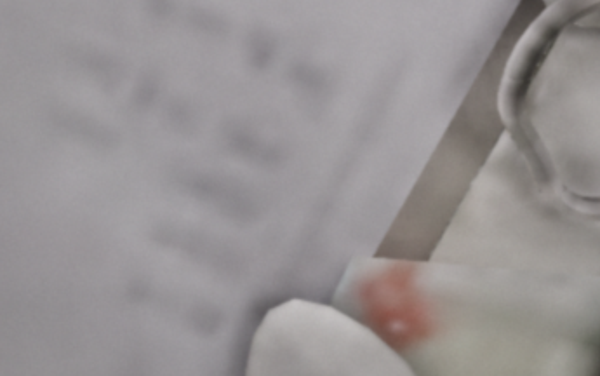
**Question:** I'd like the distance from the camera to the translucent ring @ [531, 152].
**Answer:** about 10.7cm

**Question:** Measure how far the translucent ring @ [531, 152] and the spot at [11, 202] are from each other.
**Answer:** about 7.5cm

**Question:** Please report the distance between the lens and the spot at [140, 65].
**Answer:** about 11.1cm

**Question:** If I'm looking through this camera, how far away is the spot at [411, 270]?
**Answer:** about 12.1cm

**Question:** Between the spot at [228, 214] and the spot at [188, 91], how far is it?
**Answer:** about 2.0cm

